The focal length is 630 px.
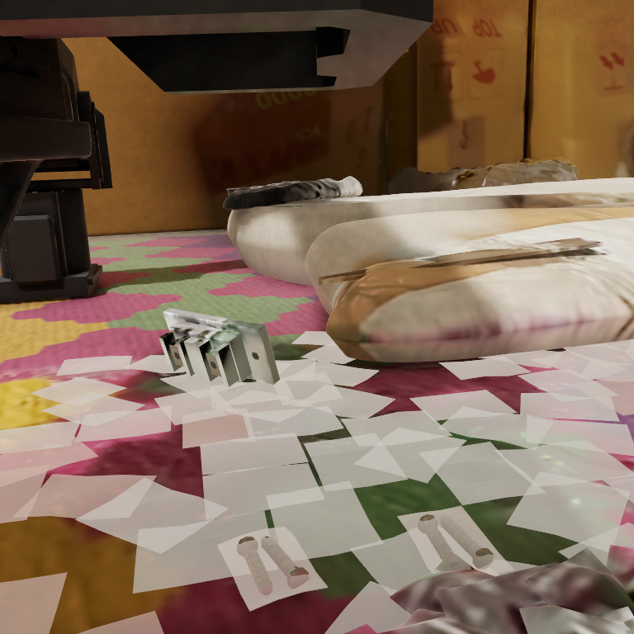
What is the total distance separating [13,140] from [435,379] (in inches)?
7.30

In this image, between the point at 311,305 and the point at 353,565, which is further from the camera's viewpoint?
the point at 311,305

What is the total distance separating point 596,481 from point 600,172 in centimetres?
106.3

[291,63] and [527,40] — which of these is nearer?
[291,63]

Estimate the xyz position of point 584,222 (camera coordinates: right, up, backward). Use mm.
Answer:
(134, 47, -317)

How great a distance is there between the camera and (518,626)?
9.8 centimetres

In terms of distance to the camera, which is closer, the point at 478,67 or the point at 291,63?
the point at 291,63

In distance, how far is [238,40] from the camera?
9.2 centimetres

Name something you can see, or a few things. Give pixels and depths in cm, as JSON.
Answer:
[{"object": "translucent square sheet", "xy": [487, 478], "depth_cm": 15.6}, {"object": "metallic bracket", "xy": [193, 334], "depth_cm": 23.8}]

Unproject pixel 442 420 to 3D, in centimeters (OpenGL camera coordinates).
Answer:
(3.9, -3.2, -19.6)

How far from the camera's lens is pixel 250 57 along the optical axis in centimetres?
9.3

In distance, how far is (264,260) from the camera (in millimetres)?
448

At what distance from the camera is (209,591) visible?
12.0cm

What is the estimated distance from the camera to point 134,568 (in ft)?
0.42

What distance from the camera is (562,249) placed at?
0.28 meters

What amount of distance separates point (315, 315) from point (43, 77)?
262 millimetres

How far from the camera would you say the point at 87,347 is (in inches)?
11.55

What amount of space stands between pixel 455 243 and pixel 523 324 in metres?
0.06
